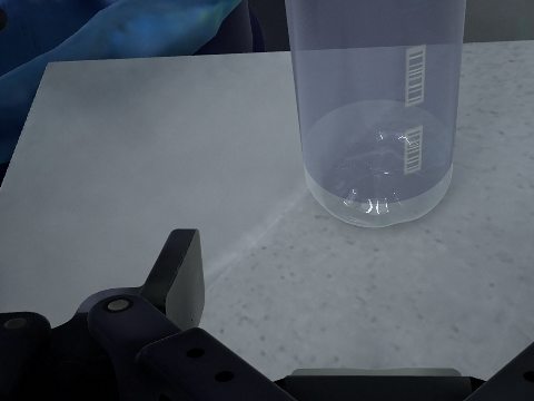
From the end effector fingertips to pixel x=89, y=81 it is 11.9 in.
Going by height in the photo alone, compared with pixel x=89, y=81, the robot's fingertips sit lower.
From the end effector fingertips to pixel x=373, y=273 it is 5.7 in.
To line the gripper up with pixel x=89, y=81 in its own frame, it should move 6.3 in to the left and 0.8 in down.
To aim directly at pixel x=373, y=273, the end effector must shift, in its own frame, down.
